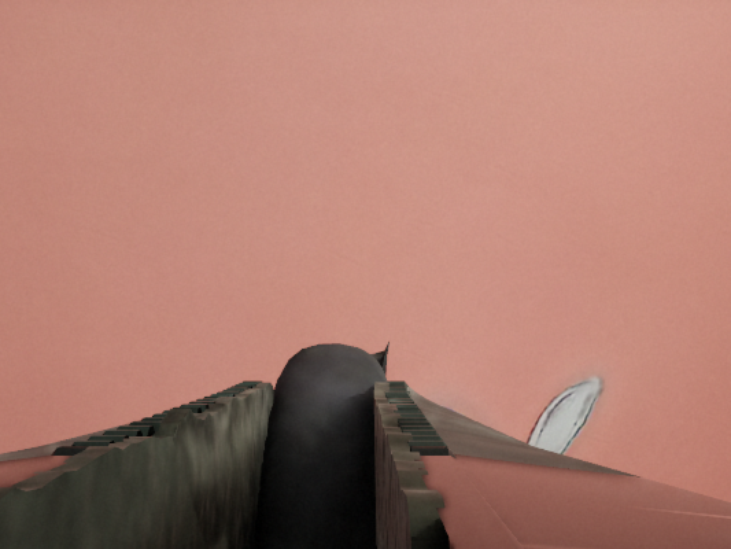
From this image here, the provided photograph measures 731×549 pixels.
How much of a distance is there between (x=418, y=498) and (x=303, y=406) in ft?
0.163

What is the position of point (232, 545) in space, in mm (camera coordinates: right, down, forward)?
(-10, 20, 66)

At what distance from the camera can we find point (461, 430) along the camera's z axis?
2.14 inches

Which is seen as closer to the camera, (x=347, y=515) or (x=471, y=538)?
(x=471, y=538)

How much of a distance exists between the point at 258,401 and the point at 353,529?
0.013m

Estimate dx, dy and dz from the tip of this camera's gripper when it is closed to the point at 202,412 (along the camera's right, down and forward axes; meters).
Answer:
(-0.007, -0.008, -0.029)

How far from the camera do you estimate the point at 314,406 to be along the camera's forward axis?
7.9 cm

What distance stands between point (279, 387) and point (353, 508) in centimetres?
1.7

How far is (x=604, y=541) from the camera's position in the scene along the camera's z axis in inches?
1.05

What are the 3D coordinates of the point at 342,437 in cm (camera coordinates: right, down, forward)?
(-0.2, 1.4, 7.6)

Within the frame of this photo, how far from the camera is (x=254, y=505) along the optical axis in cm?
7.4

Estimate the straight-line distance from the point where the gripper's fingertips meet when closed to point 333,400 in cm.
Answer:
1.2

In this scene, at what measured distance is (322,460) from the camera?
0.243 feet

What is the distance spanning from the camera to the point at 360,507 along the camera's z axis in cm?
7.3

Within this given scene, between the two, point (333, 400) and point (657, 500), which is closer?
point (657, 500)

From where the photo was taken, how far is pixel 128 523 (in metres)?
0.044

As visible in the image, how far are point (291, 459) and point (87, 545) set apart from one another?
0.037 metres

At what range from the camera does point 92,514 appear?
39mm

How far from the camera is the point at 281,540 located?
71 mm

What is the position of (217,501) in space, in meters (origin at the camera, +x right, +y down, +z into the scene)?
(-0.010, 0.015, 0.061)

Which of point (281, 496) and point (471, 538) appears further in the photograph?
point (281, 496)
